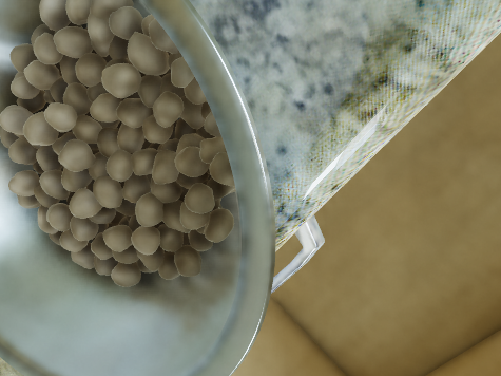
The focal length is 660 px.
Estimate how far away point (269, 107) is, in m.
0.182
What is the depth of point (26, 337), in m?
0.214
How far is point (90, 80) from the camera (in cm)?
18.9
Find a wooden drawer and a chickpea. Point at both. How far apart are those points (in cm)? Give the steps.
Wooden drawer: at (311, 227), depth ~ 31.8 cm
Chickpea: at (115, 158), depth ~ 19.1 cm
Gap across the image ~ 7.5 cm
Depth gap = 31.8 - 19.1 = 12.7 cm
Distance = sqrt(gap across the image**2 + depth gap**2) = sqrt(7.5**2 + 12.7**2) = 14.7 cm
